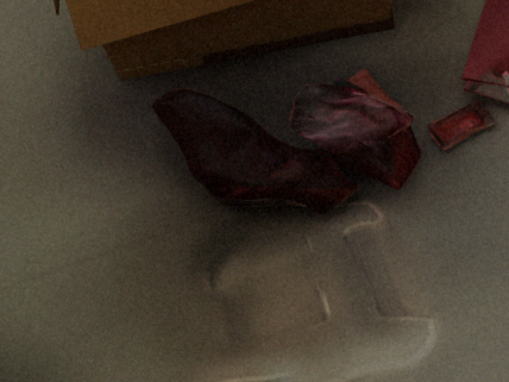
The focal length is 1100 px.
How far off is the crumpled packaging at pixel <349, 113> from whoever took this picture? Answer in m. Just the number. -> 1.63
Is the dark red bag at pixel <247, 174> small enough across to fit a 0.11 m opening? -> No
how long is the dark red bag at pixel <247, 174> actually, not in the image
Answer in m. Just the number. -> 0.31
